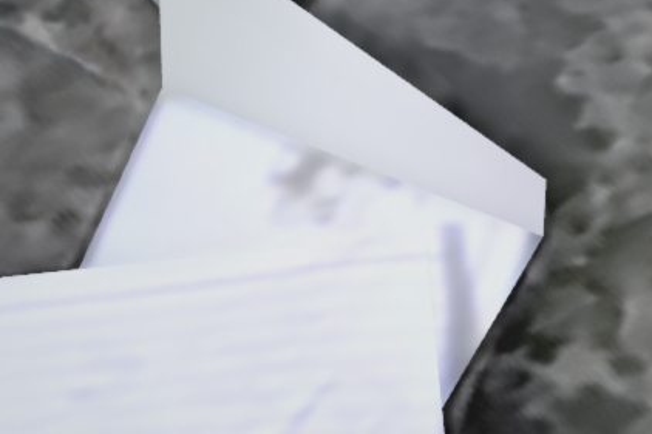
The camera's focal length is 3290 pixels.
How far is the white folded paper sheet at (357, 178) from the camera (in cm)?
90.8
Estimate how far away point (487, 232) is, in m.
0.899
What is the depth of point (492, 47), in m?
0.925
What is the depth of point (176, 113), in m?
0.907
